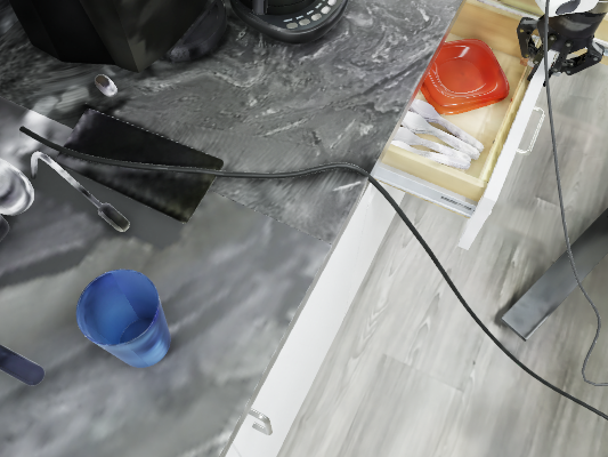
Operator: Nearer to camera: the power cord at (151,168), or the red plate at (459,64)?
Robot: the power cord
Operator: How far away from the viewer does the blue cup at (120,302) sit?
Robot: around 25.3 in
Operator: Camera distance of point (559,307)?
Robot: around 63.8 in
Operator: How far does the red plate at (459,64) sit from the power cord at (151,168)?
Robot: around 24.6 in
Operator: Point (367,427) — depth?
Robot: around 57.7 in
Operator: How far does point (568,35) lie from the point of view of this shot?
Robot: around 32.7 in
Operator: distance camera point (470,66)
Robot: around 42.7 in
